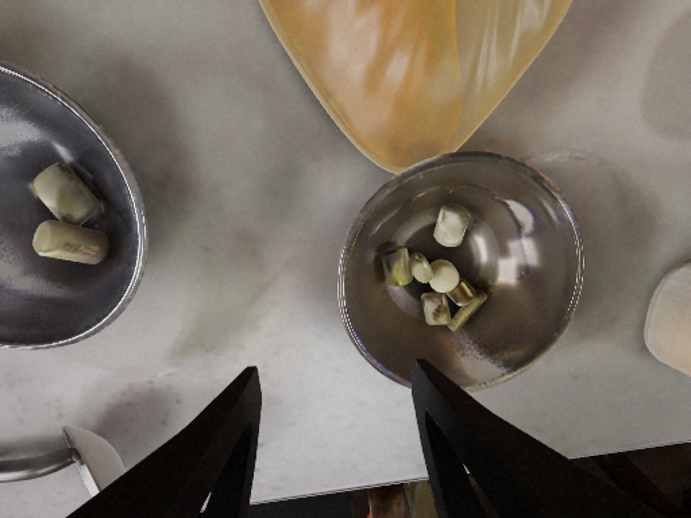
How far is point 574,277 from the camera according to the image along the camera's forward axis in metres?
0.210

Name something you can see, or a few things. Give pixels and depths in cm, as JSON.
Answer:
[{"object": "white chunk", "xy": [451, 236], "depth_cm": 23.1}, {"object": "silver steel ladle", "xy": [89, 453], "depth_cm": 22.3}]

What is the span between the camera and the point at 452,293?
24.5 cm

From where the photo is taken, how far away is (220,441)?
72mm

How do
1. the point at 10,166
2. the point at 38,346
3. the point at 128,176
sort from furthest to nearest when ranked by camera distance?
the point at 10,166, the point at 38,346, the point at 128,176

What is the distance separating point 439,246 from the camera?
0.825 ft

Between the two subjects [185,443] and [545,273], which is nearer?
[185,443]

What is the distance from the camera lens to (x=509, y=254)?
24.2cm

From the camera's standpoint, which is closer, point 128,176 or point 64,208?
point 128,176

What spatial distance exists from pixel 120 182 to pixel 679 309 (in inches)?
14.90

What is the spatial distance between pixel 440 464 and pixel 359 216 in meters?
0.132

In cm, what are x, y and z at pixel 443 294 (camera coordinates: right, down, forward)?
(6.8, 2.5, 24.6)

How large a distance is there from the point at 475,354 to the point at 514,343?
26 mm

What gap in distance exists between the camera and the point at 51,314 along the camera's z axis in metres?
0.211

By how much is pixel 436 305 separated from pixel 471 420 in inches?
6.99

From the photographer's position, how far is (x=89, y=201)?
21.7 cm

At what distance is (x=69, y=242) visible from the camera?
20.6 centimetres

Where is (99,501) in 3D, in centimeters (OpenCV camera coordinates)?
(-3.6, 3.6, 5.2)
